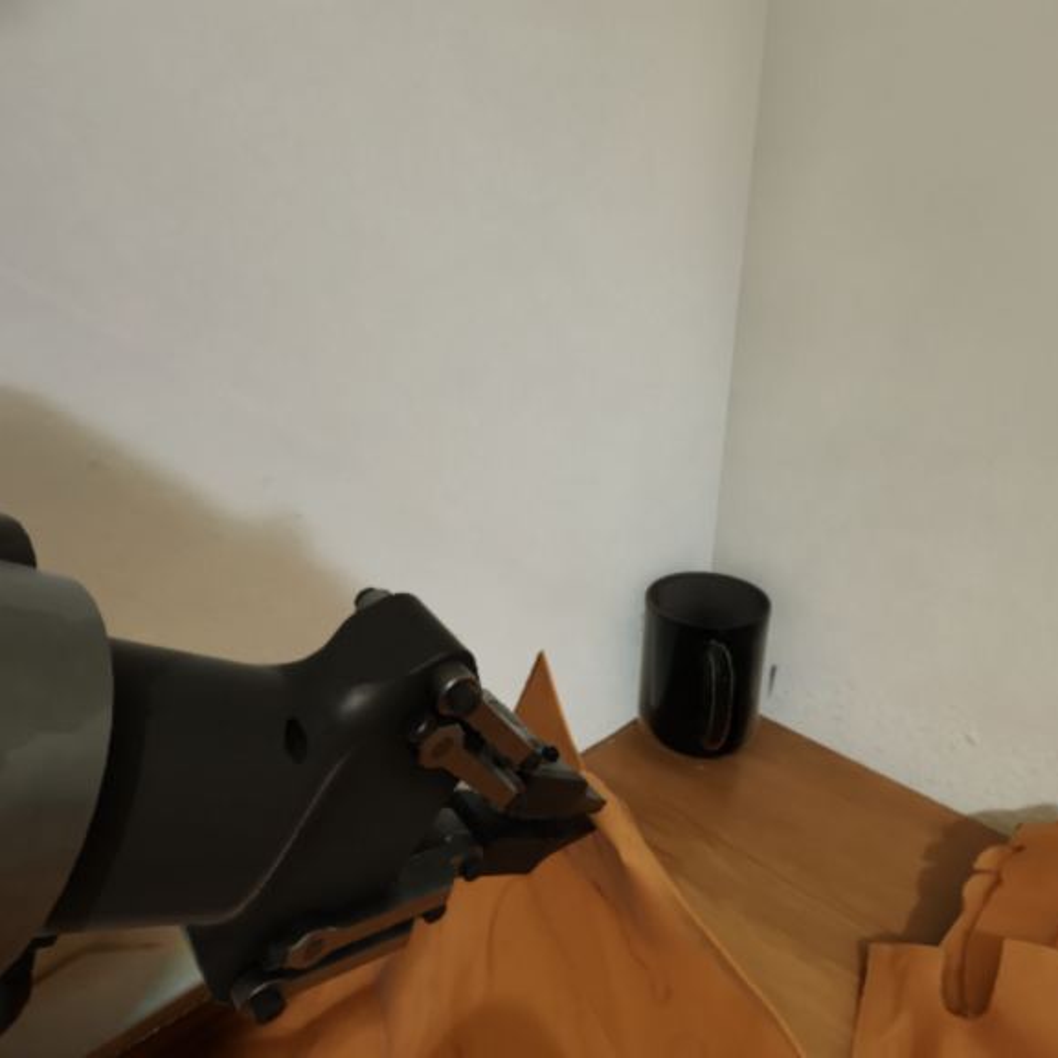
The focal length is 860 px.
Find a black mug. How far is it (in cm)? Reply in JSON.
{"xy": [695, 640], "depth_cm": 53.9}
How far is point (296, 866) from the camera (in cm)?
17.8
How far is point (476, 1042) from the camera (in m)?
0.34
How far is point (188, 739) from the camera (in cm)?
14.2
